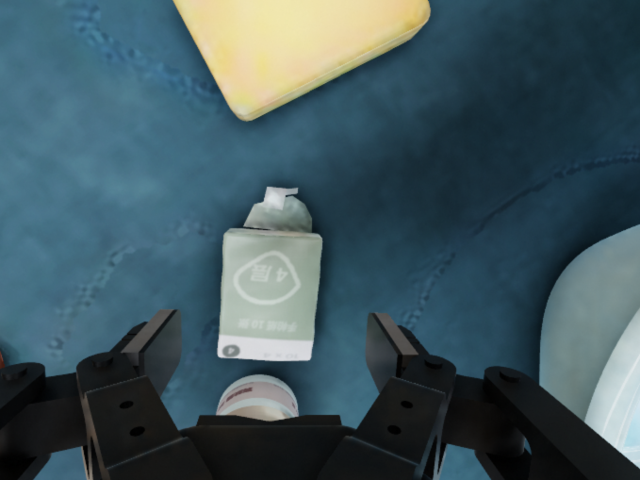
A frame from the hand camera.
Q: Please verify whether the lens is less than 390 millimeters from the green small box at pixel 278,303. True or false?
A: True
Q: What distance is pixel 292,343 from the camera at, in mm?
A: Approx. 215 millimeters
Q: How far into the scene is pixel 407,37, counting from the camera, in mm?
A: Approx. 194 millimeters
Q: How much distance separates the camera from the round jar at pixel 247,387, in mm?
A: Approx. 222 millimeters
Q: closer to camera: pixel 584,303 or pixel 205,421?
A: Pixel 205,421
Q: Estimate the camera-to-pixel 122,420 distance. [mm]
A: Approx. 66 millimeters
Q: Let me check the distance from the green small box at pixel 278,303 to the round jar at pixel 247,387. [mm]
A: Approx. 58 millimeters
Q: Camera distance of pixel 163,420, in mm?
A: Approx. 67 millimeters
